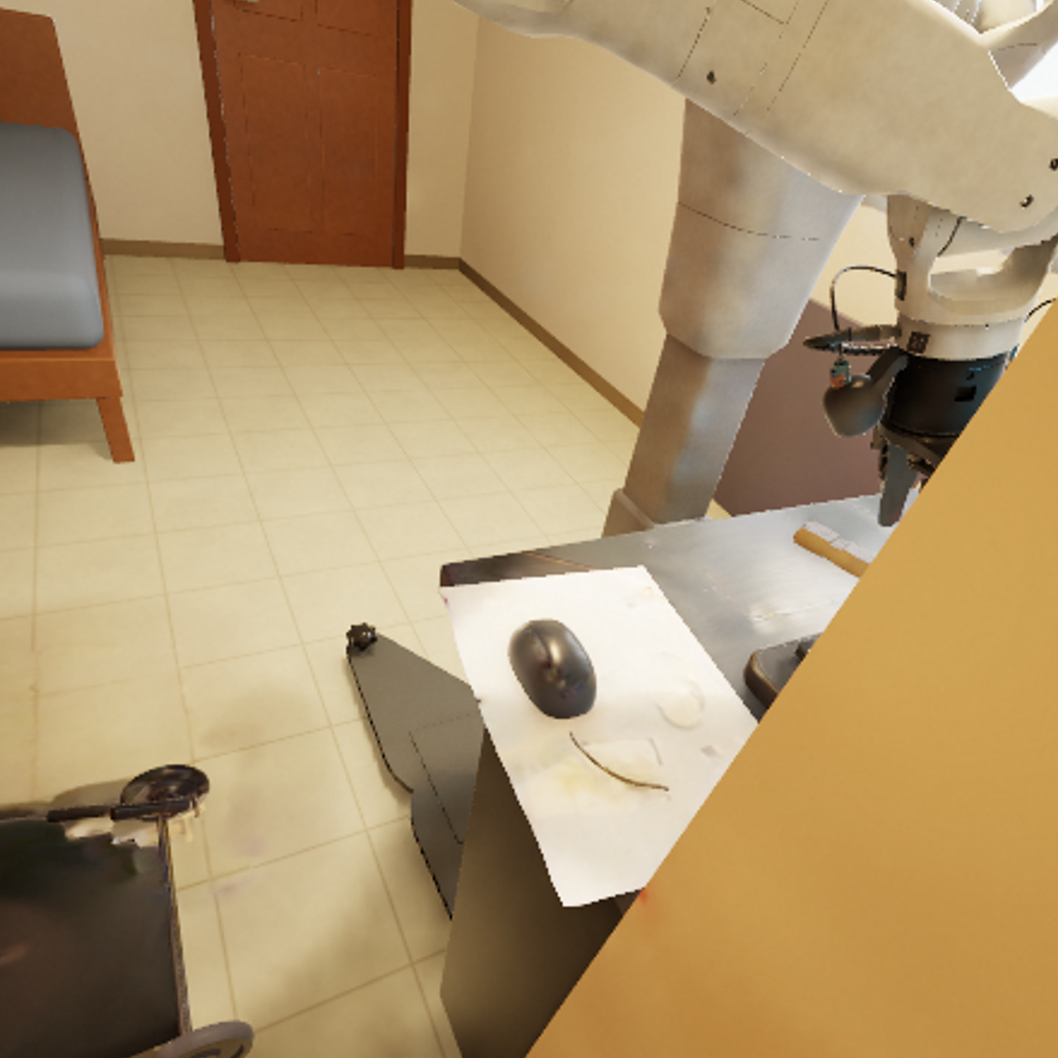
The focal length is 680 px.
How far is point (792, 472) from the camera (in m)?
2.060
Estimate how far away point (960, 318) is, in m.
0.418
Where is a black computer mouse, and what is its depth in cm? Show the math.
Location: (568, 684)
Endpoints: (529, 620), (577, 716)
Apparent span = sqrt((577 - 529)**2 + (716 - 620)**2) = 107 px
True span ~ 8.6 cm
Depth = focal length * true span / apparent span = 680 * 8.6 / 107 = 54.7 cm
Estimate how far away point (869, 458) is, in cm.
182.5
